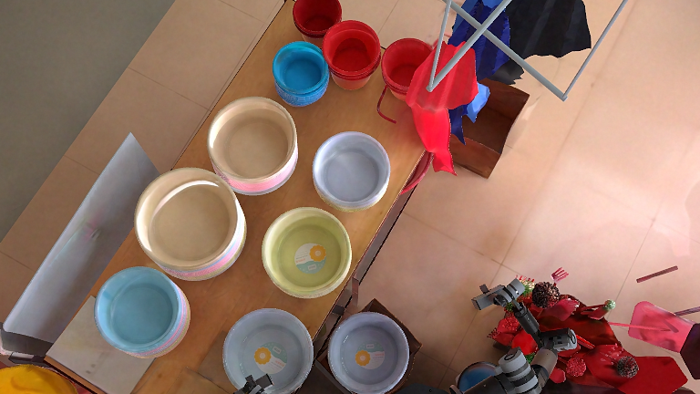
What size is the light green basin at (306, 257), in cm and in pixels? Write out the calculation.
Actual size ~ 36.4 cm
Opposite edges: (261, 251), (350, 251)
Size in pixels = 350 - 261 = 89 px
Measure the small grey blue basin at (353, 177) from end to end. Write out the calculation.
Actual size ~ 32.4 cm
Opposite edges: (312, 169), (389, 169)
Size in pixels = 389 - 312 = 77 px
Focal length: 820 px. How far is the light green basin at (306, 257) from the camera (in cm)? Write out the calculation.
Depth = focal length * actual size / size in pixels = 820 * 36.4 / 89 = 335.4 cm
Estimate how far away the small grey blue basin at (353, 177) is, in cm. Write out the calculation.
Depth = focal length * actual size / size in pixels = 820 * 32.4 / 77 = 345.0 cm
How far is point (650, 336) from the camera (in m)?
3.952
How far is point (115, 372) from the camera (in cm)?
340.7
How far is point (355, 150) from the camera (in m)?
3.568
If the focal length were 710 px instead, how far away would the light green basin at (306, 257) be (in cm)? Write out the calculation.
Depth = focal length * actual size / size in pixels = 710 * 36.4 / 89 = 290.4 cm
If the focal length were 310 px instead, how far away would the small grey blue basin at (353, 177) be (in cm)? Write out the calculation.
Depth = focal length * actual size / size in pixels = 310 * 32.4 / 77 = 130.4 cm
